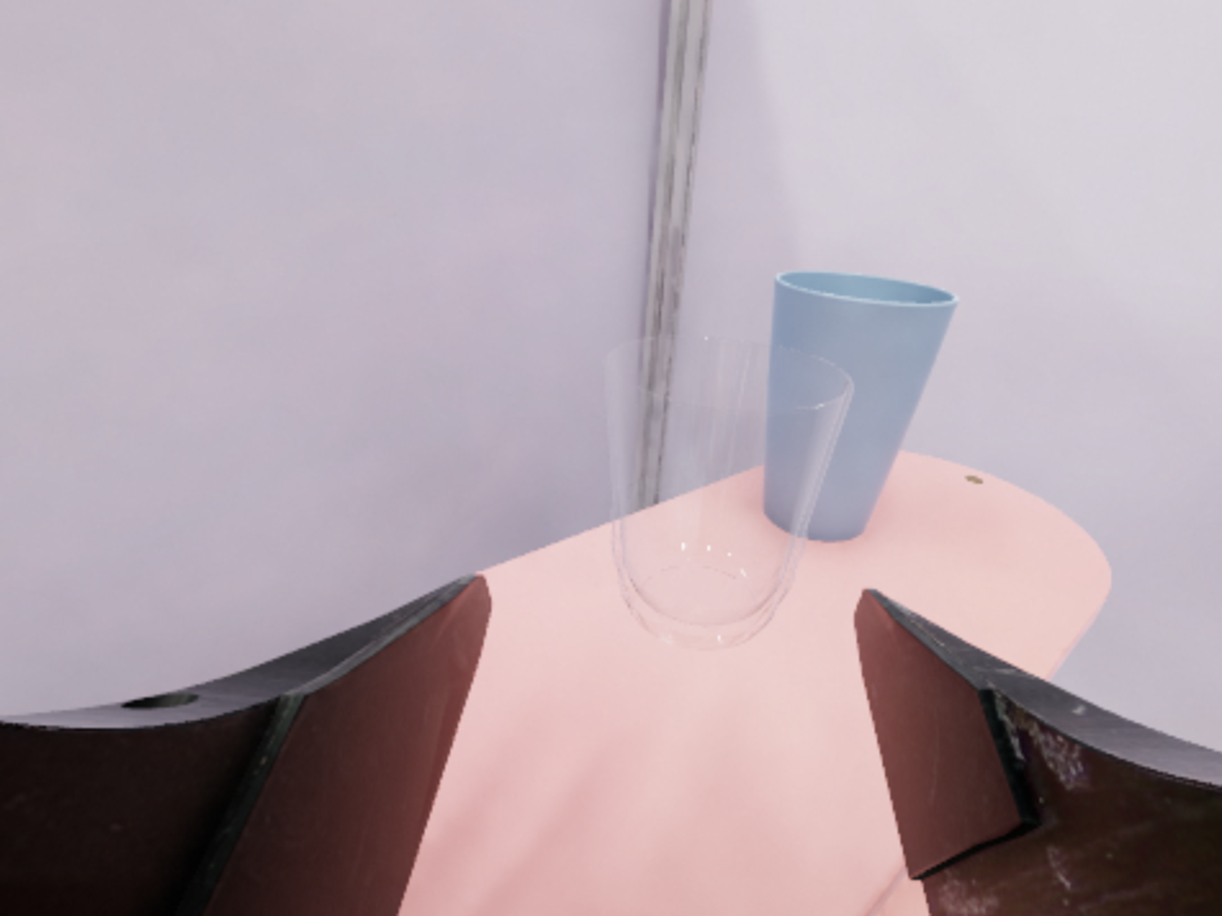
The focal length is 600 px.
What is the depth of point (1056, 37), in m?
0.468
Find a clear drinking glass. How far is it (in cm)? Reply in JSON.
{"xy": [698, 472], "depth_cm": 17.8}
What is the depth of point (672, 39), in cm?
56.4
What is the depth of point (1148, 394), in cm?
52.7
